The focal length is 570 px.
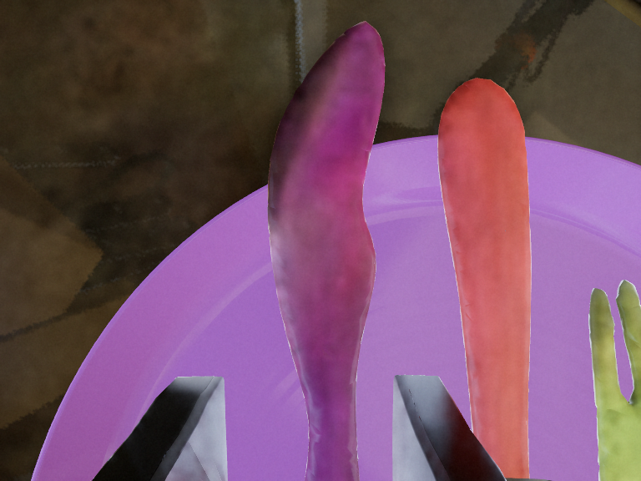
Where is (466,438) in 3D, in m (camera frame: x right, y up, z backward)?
(0.016, -0.022, -0.063)

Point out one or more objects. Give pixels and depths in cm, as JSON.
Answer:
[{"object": "purple utensil", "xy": [318, 260], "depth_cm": 11.6}, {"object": "red orange utensil", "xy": [474, 211], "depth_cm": 11.9}]

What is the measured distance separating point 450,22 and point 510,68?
20mm

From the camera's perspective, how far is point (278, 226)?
0.117 metres

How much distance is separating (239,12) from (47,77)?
2.10 inches

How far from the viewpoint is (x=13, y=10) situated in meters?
0.153

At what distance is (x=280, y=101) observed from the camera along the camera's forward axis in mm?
148

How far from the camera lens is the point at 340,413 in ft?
0.379

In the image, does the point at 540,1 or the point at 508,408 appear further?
the point at 540,1

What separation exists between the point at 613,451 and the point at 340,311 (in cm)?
6.8

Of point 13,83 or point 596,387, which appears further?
point 13,83

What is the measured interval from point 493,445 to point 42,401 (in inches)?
4.08

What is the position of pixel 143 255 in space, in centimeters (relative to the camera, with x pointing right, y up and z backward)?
(-4.4, -0.4, -14.1)

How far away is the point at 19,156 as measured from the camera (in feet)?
0.477

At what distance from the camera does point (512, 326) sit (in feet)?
0.387

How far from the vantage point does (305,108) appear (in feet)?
0.394

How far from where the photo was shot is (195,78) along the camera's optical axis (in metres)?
0.149
